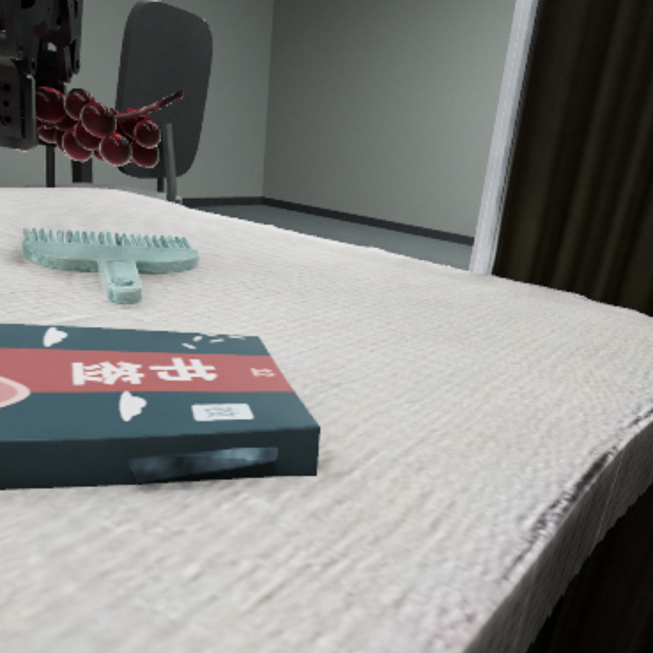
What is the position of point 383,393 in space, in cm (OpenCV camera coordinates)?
(2.5, 3.0, 28.4)

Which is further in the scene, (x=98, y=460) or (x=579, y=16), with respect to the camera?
(x=579, y=16)

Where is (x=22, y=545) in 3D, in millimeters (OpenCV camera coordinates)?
(-74, 54, 162)

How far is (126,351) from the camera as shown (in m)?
0.26

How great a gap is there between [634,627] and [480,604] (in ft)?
1.87

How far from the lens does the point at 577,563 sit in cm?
25.3

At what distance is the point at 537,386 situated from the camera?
314mm

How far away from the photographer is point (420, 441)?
23.7 cm

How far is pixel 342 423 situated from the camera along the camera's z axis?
0.25 meters

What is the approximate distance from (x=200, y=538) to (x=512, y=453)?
124mm

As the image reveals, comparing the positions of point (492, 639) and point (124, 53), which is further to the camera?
point (124, 53)

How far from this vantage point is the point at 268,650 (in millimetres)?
133

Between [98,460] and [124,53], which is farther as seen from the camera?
[124,53]

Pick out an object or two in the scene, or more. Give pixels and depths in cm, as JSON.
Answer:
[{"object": "green brush", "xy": [133, 261], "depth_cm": 44.8}]

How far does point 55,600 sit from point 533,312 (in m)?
0.40

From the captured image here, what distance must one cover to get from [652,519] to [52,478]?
56.9 cm

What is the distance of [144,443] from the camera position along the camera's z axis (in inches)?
7.56

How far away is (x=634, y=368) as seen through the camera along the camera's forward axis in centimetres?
37.4
